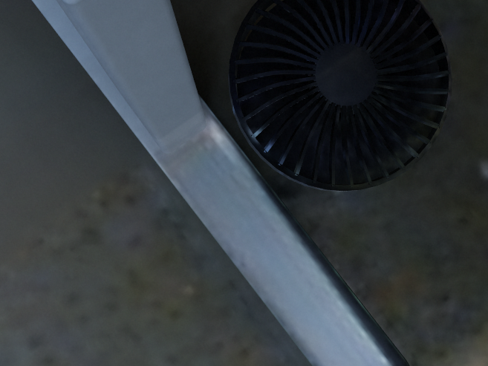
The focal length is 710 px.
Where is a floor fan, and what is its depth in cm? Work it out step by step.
Location: (350, 60)
Opposite edges: (228, 78), (452, 78)
Size in pixels = 452 - 228 = 224 px
Real size: about 21.0 cm
Distance = focal length * real size / size in pixels = 710 * 21.0 / 224 = 66.6 cm
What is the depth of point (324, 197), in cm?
70.8
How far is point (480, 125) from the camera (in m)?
0.729
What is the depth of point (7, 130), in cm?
69.8
